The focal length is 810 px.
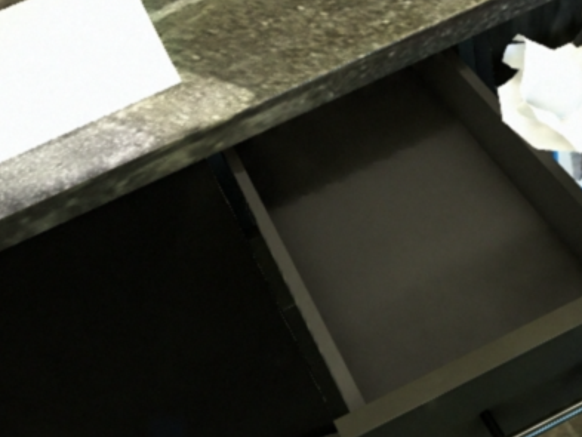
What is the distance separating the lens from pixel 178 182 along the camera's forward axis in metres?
0.823

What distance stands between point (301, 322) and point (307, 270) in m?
0.229

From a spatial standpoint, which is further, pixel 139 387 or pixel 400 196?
pixel 139 387

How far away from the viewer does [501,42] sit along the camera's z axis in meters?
1.372

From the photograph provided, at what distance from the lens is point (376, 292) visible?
0.789 meters

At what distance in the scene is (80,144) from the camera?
80.2cm

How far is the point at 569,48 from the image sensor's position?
2.024ft

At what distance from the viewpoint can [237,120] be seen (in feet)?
2.556

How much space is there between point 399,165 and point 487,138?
0.341ft

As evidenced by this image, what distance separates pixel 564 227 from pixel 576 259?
0.113ft

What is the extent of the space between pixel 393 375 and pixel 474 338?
0.269ft

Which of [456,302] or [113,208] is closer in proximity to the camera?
[456,302]

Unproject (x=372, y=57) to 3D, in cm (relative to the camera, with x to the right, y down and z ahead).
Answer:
(7.9, -15.6, 78.4)

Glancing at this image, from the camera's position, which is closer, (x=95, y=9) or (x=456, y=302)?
(x=456, y=302)

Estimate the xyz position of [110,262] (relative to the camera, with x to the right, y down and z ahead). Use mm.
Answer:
(-188, 47, 862)

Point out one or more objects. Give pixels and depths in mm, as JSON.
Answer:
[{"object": "crumpled white paper", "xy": [575, 88], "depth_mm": 559}, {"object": "white paper sheet", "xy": [77, 80], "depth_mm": 870}]

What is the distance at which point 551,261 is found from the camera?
0.758 metres

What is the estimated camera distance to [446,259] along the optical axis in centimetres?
79.2
